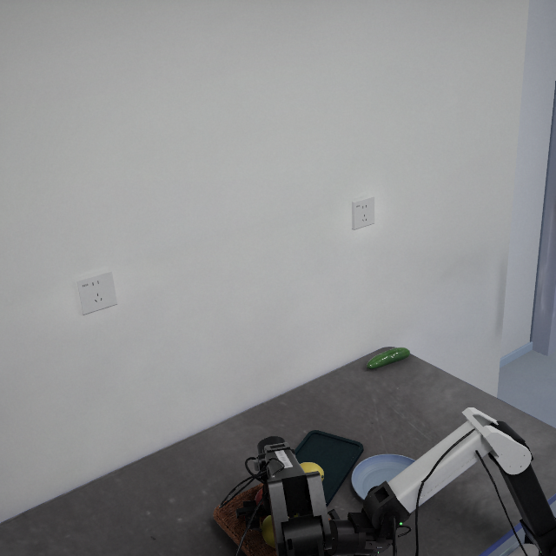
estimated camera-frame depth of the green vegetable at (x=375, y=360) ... 2.13m
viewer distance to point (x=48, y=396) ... 1.57m
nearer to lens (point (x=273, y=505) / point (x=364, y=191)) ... point (x=273, y=505)
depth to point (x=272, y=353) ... 1.97m
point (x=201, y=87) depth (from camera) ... 1.59m
